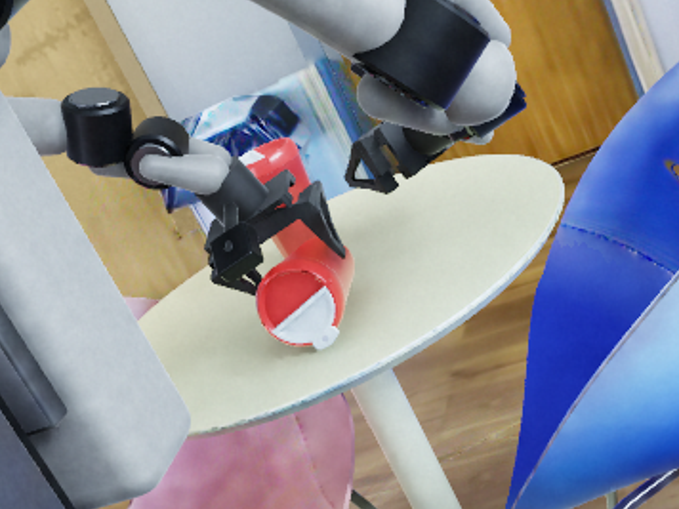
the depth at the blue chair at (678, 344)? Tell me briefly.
About 89.9cm from the camera.
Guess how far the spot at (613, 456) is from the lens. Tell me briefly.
97.0cm or so.
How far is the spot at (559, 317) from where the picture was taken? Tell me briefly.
Somewhere near 145.3cm.
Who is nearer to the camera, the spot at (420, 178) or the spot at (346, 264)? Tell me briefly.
The spot at (346, 264), by the look of it.
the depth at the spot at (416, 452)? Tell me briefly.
About 126.9cm.
